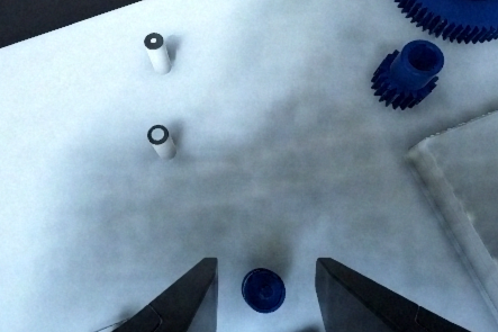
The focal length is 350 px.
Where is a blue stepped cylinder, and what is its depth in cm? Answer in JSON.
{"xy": [265, 290], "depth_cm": 10.6}
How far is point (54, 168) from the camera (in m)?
0.14
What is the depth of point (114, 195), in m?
0.14
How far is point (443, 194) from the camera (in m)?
0.13
